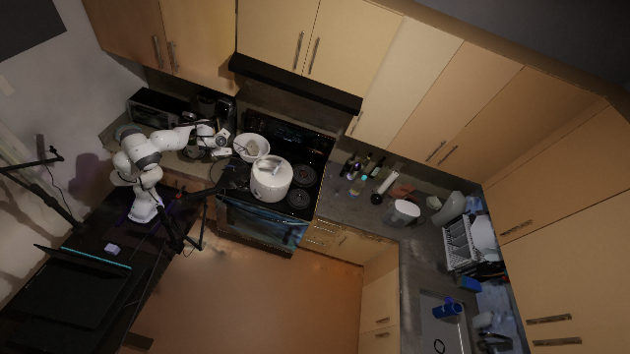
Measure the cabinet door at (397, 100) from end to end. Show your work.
True size ≈ 75.1 cm
Opposite edges: (375, 146), (434, 26)
Size in the image = √((434 − 375)² + (146 − 26)²) = 134 px
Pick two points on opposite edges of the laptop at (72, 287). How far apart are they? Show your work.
True size ≈ 31.6 cm
Opposite edges: (63, 321), (81, 256)
Size in the image = √((81 − 63)² + (321 − 256)²) = 67 px
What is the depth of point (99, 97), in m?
1.674
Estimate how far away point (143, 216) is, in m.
1.628
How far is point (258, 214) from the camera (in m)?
1.855
